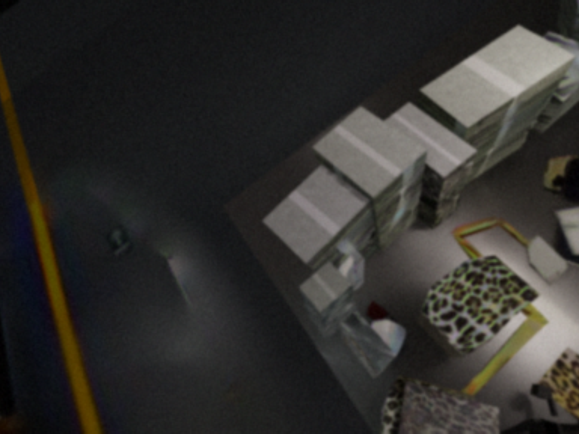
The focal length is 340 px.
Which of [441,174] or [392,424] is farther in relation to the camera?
[392,424]

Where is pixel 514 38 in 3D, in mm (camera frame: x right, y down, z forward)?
(563, -441, 844)

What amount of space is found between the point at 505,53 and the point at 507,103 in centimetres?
14.9

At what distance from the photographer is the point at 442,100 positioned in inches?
32.39

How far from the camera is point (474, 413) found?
75.9 centimetres

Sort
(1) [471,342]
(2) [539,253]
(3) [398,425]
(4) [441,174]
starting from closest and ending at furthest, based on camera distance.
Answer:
(1) [471,342] → (4) [441,174] → (3) [398,425] → (2) [539,253]

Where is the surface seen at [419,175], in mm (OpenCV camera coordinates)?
(316, -99, 809)

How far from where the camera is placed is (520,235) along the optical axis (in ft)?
3.180

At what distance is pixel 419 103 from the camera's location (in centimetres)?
88.7

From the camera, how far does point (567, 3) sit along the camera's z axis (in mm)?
1112

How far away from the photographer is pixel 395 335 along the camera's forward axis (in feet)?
2.747

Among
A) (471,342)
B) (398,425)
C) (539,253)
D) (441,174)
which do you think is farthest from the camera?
(539,253)

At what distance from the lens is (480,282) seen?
73.2 cm

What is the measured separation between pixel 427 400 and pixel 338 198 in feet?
1.683

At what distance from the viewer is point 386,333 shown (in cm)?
83.1

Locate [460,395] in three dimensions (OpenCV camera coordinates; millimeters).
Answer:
(408, 418, 800)

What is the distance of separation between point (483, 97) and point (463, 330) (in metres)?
0.531

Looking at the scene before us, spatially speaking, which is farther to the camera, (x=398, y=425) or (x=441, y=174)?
(x=398, y=425)

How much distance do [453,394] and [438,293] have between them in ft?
0.874

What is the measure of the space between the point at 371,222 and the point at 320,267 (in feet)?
0.573

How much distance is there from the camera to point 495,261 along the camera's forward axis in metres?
0.742

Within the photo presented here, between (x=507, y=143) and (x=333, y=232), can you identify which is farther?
(x=507, y=143)

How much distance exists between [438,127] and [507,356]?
23.55 inches
